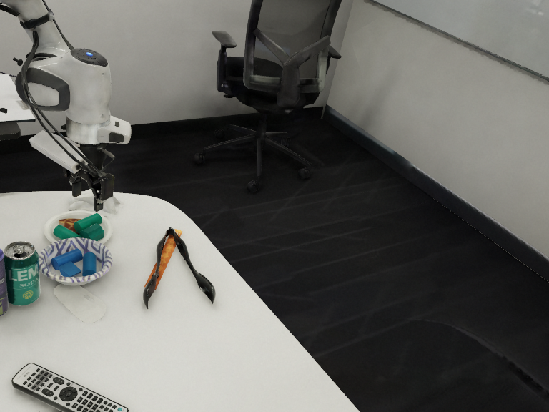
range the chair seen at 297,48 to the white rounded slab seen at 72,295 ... 2.06 metres
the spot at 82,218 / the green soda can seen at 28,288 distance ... 0.31 metres
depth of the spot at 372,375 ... 2.10 metres
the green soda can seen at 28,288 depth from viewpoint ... 1.05 metres
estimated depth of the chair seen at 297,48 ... 2.85 metres
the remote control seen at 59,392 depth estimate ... 0.91 metres
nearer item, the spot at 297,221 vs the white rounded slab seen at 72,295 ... the white rounded slab seen at 72,295
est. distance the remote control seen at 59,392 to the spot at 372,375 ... 1.44 metres
